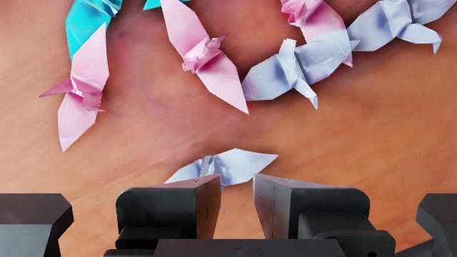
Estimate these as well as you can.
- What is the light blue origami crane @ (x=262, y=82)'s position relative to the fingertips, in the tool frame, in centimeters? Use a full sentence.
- To land the fingertips on the light blue origami crane @ (x=262, y=82), translate the gripper 2.6 cm to the right, 4.7 cm up and 10.4 cm forward.
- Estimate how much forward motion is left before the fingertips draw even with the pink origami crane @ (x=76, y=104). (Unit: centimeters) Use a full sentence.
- In the gripper's forward direction, the gap from the tips to the pink origami crane @ (x=76, y=104) measures 10.7 cm.
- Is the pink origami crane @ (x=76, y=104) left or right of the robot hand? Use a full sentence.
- The lateral correction needed for the pink origami crane @ (x=76, y=104) is to the left.
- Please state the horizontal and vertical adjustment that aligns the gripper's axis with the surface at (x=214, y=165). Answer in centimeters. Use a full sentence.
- To line the gripper up with the surface at (x=214, y=165) in its own frame, it should move 1.9 cm to the left and 3.4 cm down.
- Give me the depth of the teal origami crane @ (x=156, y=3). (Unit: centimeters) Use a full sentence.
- In camera coordinates, the teal origami crane @ (x=156, y=3) has a depth of 24.5 cm.
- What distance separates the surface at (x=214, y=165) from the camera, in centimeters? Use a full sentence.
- Looking through the camera, the surface at (x=214, y=165) is about 28.8 cm away.
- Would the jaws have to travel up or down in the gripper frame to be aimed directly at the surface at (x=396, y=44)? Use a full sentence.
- In the gripper frame, the vertical direction toward the surface at (x=396, y=44) is up.
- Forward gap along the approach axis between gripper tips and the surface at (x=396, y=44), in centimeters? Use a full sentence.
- The gripper's remaining advance to be level with the surface at (x=396, y=44) is 11.5 cm.
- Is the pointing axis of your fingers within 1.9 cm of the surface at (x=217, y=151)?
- no
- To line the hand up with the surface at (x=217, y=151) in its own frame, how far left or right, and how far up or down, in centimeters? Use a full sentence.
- In the gripper's frame, pointing the fingers straight at the surface at (x=217, y=151) calls for a shift of 1.7 cm to the left and 2.6 cm down.
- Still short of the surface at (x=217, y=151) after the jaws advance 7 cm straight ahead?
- yes
